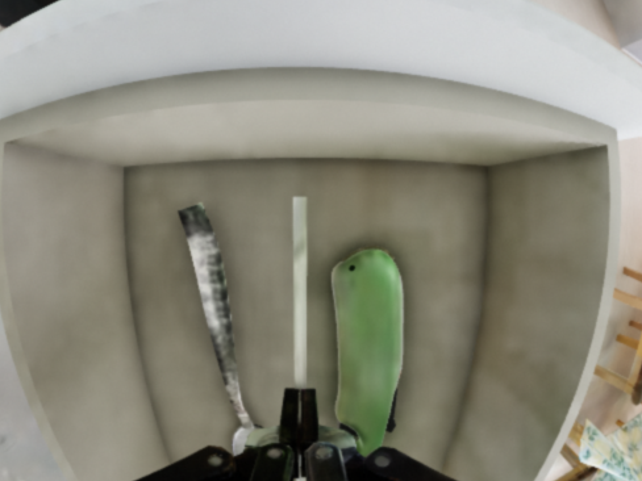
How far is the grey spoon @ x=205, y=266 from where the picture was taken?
14.6 cm
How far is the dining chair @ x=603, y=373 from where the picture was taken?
90.2 cm
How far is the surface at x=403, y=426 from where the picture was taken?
19.6 cm
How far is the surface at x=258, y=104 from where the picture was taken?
7.5 cm
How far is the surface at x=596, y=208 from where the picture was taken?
9.3 cm
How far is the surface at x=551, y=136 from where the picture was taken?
8.7 cm
